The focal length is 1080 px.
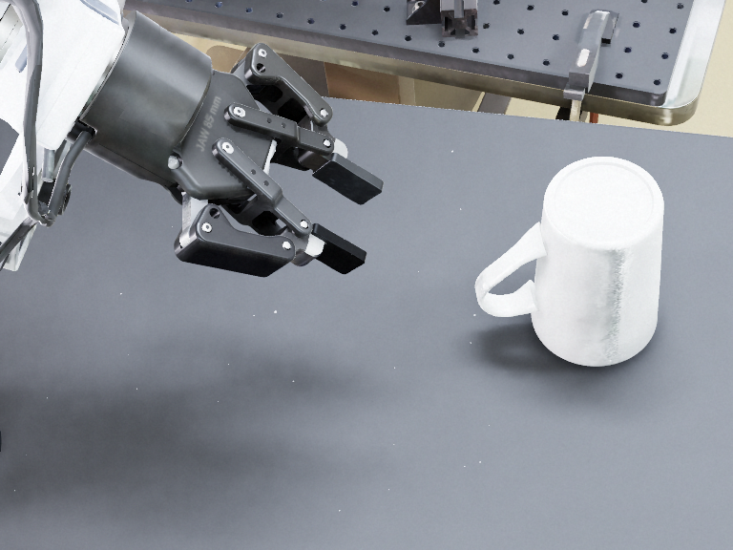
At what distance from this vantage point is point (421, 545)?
2.188 feet

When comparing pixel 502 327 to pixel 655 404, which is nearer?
pixel 655 404

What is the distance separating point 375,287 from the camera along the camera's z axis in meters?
0.778

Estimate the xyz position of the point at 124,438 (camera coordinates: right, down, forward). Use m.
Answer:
(-0.164, 0.111, 0.735)

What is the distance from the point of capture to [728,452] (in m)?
0.676

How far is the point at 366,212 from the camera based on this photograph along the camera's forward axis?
818 mm

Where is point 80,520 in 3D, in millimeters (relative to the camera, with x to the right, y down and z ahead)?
(-186, 160, 705)

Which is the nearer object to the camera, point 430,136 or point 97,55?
point 97,55

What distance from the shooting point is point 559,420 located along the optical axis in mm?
702

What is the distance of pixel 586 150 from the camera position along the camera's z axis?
2.706 ft

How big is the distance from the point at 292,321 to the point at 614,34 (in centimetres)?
36.7

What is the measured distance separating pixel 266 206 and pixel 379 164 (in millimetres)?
280

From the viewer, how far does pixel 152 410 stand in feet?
2.444

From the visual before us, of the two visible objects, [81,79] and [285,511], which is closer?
[81,79]

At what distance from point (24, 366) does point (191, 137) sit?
301 millimetres

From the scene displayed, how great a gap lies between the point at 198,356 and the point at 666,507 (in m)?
0.330

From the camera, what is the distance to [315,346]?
757 millimetres
